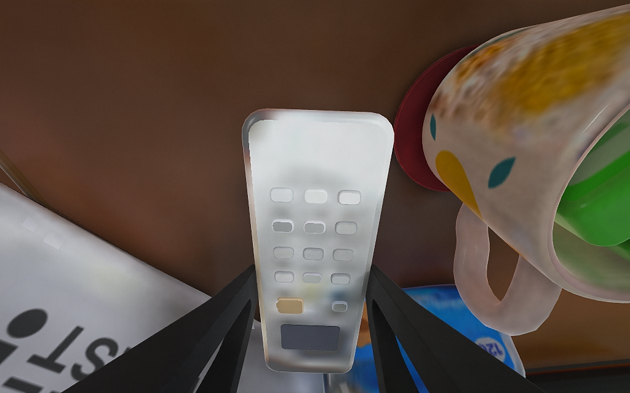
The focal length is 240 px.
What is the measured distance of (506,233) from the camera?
9.0 centimetres

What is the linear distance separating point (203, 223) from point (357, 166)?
15.9 cm

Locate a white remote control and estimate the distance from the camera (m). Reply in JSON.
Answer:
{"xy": [318, 290], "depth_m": 0.107}

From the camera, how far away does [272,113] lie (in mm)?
74

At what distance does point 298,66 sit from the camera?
0.142 metres

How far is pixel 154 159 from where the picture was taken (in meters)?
0.171

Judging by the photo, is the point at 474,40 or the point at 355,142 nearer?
the point at 355,142

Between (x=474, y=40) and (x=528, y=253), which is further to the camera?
(x=474, y=40)

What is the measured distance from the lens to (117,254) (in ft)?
0.634

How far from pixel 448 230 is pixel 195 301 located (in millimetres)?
224

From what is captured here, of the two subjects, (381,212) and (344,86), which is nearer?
(344,86)

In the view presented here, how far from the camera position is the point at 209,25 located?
13.4 cm

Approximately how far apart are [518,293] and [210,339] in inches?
4.89

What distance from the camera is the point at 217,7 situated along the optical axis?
5.12 inches

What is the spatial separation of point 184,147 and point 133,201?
67 mm

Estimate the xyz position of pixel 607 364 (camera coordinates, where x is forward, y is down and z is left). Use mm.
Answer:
(272, 189, -329)

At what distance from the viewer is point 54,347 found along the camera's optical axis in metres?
0.145

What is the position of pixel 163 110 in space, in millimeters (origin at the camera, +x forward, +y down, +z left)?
(156, -55, 97)
